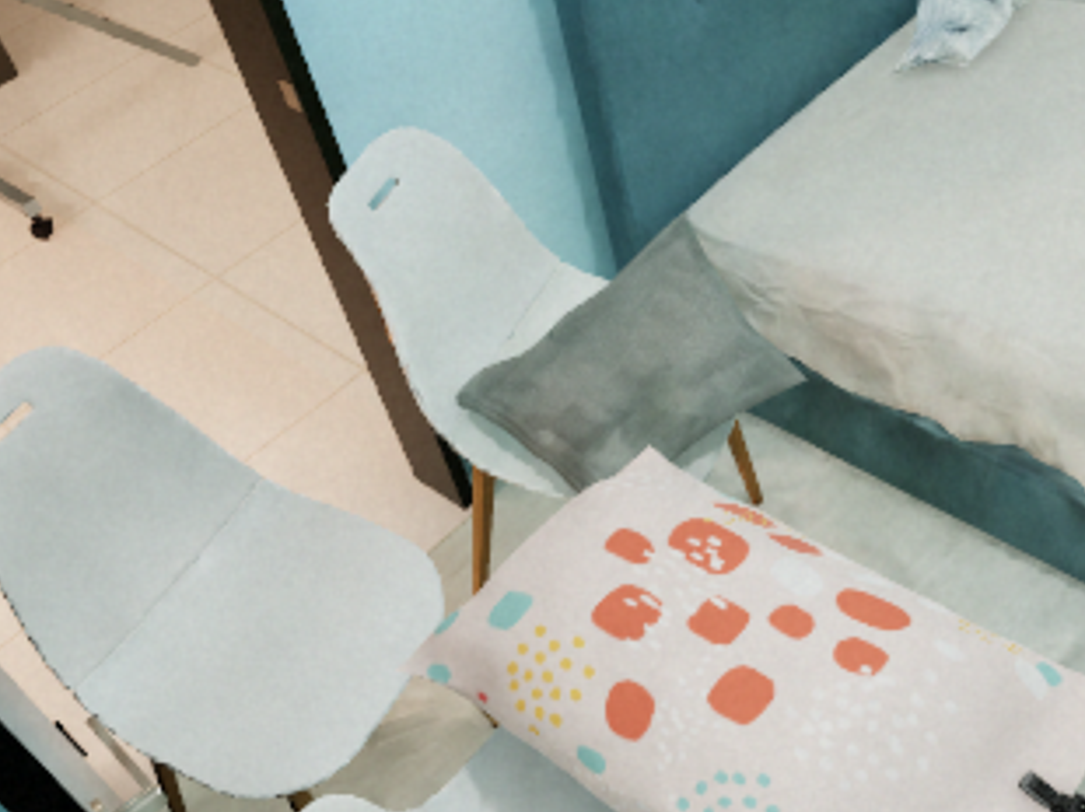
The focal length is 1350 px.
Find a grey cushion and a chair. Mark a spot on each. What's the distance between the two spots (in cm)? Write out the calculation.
Grey cushion: at (652, 337), depth ~ 193.9 cm
Chair: at (239, 575), depth ~ 198.2 cm
Offset across the image ~ 69.6 cm
Depth offset = 198.2 - 193.9 = 4.3 cm
Straight-line distance = sqrt(offset across the image**2 + depth offset**2) = sqrt(69.6**2 + 4.3**2) = 69.7 cm
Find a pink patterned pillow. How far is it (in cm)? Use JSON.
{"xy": [649, 628], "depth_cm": 144.7}
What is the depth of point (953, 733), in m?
1.363
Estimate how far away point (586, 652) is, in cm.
145.4
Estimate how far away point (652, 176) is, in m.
2.360
